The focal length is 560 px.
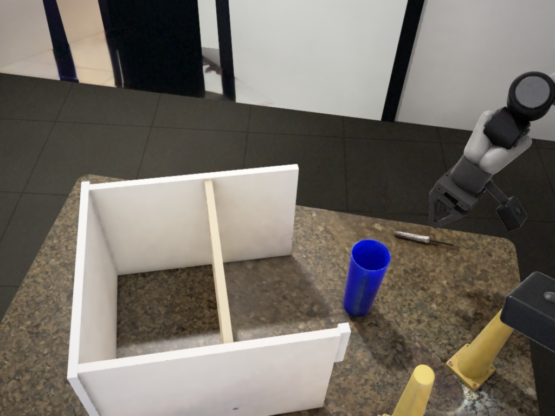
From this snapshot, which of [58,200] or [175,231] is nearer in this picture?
[175,231]

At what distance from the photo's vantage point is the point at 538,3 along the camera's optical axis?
7.268 feet

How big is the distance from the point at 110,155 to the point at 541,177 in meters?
1.956

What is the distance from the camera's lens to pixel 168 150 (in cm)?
257.5

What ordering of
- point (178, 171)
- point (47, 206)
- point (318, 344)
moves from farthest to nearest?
point (178, 171), point (47, 206), point (318, 344)

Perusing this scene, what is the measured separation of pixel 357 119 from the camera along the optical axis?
2761 mm

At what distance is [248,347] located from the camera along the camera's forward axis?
711 millimetres

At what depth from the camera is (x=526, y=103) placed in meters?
0.812

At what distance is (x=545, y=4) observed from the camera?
221.3 cm

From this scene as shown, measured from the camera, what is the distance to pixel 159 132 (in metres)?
2.649

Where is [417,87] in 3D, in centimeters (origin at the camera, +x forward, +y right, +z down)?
(259.6, 64.6, -55.8)

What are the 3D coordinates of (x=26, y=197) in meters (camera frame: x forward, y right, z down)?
(2.360, -1.057, -0.042)

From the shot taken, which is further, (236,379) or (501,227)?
(501,227)

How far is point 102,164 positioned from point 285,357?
196.4 cm

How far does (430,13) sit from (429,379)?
1.908 m

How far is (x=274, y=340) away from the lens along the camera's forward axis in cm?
71.8

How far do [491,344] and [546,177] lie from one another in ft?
6.239
